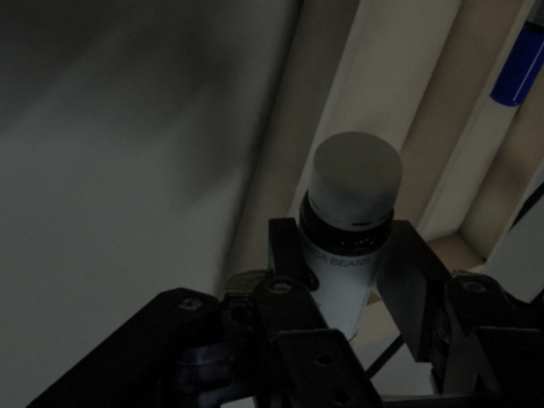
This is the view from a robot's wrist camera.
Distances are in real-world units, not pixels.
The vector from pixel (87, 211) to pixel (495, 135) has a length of 235 mm.
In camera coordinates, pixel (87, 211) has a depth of 199 mm.
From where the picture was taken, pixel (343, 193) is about 136 mm away.
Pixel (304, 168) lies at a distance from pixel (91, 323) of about 101 mm.
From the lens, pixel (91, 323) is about 230 mm away.
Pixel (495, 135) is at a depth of 339 mm.
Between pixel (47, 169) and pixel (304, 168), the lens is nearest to pixel (47, 169).
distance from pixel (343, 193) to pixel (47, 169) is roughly 96 mm
